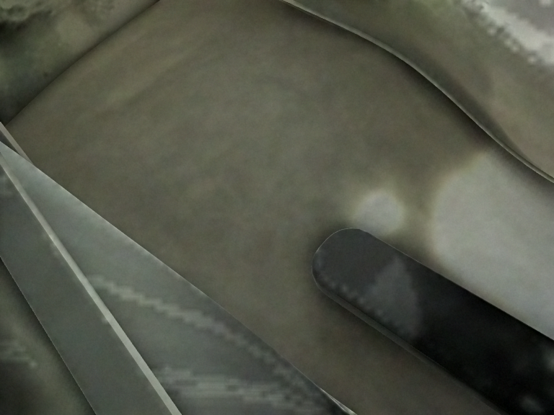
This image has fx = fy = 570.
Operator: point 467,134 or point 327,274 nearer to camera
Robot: That would be point 327,274.
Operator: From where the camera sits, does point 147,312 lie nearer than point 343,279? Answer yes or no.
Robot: Yes
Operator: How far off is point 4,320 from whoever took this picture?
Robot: Approximately 13.1 cm.
